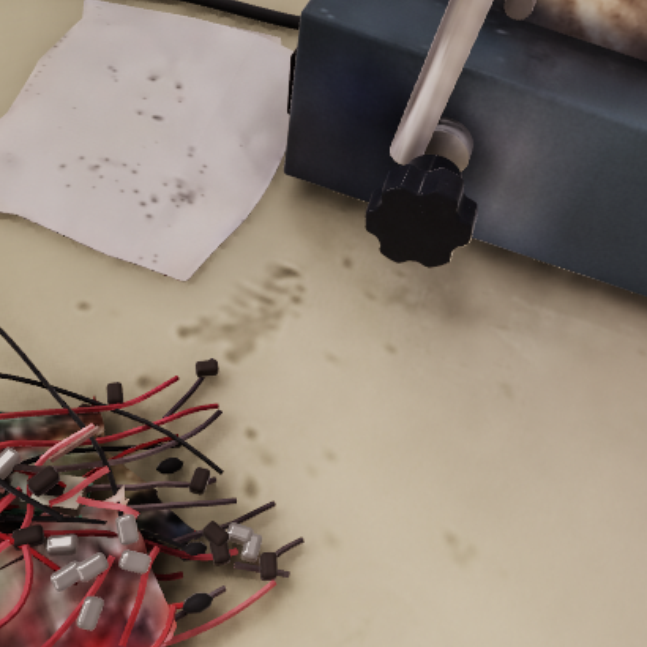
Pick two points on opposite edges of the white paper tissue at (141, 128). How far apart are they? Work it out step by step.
Physical span ≈ 9.4 cm
Edges: (23, 88), (274, 174)
Apparent span = sqrt((274 - 23)^2 + (174 - 88)^2) = 265 px
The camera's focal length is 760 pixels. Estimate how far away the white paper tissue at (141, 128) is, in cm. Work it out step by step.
Distance from the camera = focal length * physical span / apparent span = 760 * 9.4 / 265 = 27.0 cm
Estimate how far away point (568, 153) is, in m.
0.218
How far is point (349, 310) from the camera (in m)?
0.232
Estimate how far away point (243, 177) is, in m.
0.258
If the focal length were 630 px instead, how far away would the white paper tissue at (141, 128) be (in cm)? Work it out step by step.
Distance from the camera = focal length * physical span / apparent span = 630 * 9.4 / 265 = 22.3 cm
